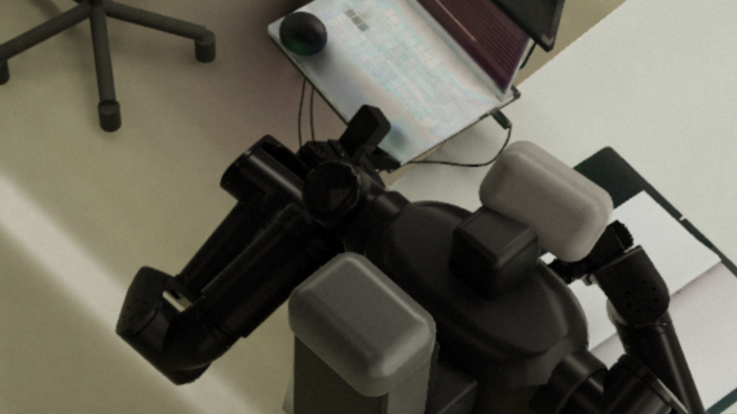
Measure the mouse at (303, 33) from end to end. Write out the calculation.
Physical span ≈ 7.9 cm
Edges: (279, 33), (327, 33)
Span in the image = 327 - 279 = 48 px
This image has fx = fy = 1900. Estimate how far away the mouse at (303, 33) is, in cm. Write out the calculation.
Distance = focal length * physical span / span in the image = 1900 * 7.9 / 48 = 312.7 cm
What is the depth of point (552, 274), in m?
2.335
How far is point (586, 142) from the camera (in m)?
3.254
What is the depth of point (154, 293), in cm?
247.8
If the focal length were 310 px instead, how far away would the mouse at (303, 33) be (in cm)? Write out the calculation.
Distance = focal length * physical span / span in the image = 310 * 7.9 / 48 = 51.0 cm
